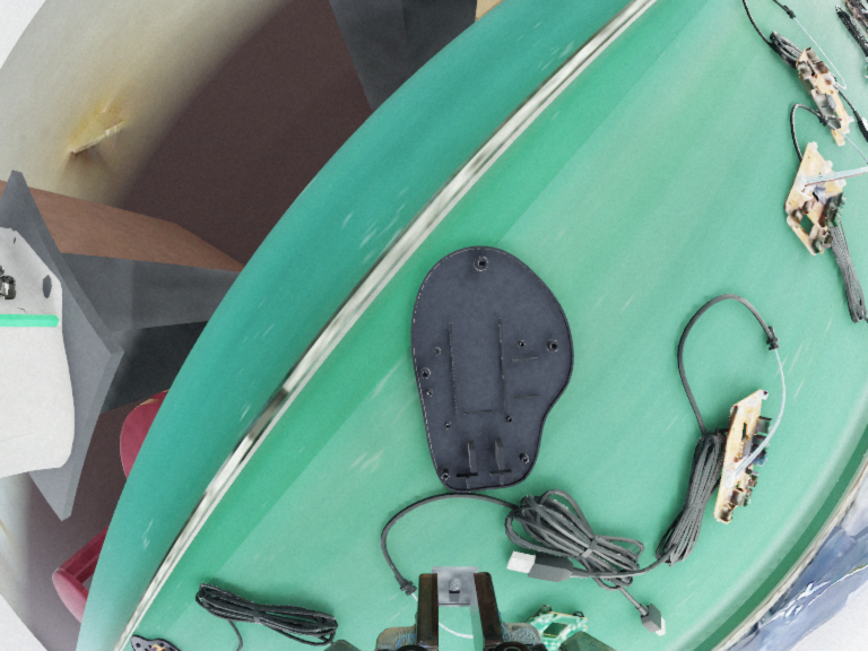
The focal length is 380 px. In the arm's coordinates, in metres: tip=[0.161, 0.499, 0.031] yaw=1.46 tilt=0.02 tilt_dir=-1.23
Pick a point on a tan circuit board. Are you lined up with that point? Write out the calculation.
Tan circuit board: pixel (824, 218)
Going straight down, the gripper lands at: (451, 518)
Error right in the picture ≈ 0.252 m
Error up in the picture ≈ 0.170 m
Picture right, in the arm's axes = (cos(yaw), sin(yaw)) = (cos(1.46), sin(1.46)) = (0.111, 0.994)
Picture up, in the arm's axes = (-sin(yaw), cos(yaw)) = (-0.994, 0.111)
Move = error right · picture right + error up · picture up = 0.252 · (0.111, 0.994) + 0.170 · (-0.994, 0.111) = (-0.141, 0.269) m
Target = tip + move = (0.161, 0.499) + (-0.141, 0.269) = (0.020, 0.768) m
Distance to move = √((-0.141)² + 0.269²) = 0.304 m
Lined up (within 0.02 m)? 0.304 ≥ 0.02, so no
